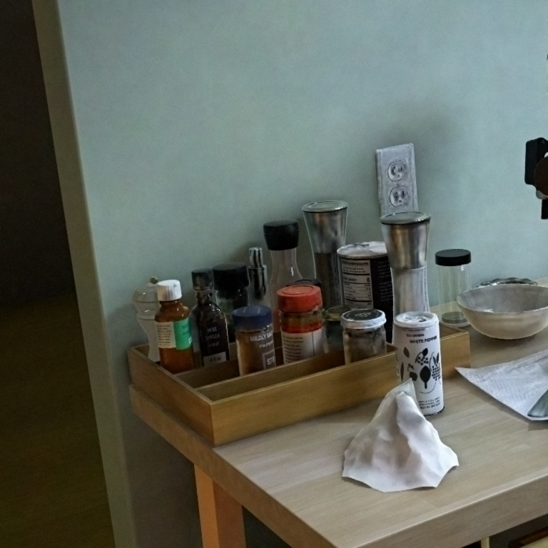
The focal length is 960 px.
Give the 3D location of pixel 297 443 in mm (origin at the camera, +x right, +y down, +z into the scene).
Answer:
(25, 185, 1051)

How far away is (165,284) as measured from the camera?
46.03 inches

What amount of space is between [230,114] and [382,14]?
0.913 feet

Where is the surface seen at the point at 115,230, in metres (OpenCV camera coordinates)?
(-0.205, -0.056, 1.249)

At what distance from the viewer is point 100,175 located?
1.23 m

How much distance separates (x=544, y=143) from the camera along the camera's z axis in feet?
4.13

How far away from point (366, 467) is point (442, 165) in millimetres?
654

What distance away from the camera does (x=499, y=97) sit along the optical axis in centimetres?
150.5

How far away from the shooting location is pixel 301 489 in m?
0.94

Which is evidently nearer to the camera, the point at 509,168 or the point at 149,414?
the point at 149,414

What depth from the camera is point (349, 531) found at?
85.6cm

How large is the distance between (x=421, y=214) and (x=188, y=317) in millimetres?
318

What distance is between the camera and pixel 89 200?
1225 mm

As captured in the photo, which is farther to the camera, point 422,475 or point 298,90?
point 298,90

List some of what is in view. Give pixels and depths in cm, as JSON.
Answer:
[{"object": "white napkin", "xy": [521, 379], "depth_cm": 116.6}, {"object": "crumpled tissue", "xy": [389, 444], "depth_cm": 95.7}, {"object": "bowl", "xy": [522, 317], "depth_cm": 126.3}, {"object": "bottle", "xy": [178, 333], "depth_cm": 117.2}]

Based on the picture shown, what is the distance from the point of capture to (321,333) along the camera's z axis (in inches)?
47.08

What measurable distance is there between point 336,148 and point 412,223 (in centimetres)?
25.3
